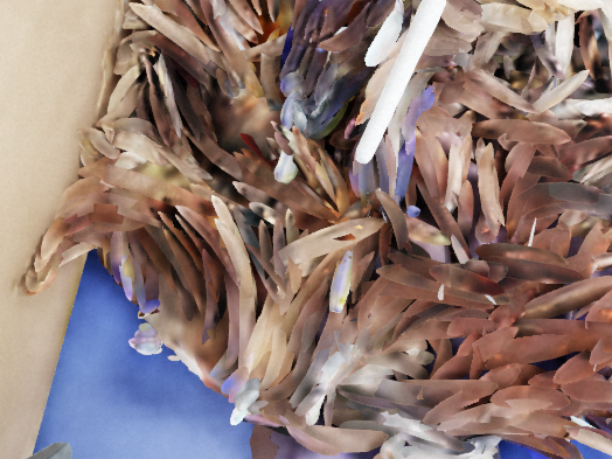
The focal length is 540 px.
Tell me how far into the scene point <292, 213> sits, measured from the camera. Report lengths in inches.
7.7 in.
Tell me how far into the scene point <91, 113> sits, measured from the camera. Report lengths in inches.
9.4 in.
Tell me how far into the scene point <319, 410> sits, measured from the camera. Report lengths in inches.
8.3 in.
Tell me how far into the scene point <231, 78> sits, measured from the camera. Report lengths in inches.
9.2 in.
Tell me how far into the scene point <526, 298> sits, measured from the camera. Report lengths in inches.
8.0 in.
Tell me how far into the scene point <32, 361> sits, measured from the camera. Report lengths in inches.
8.7 in.
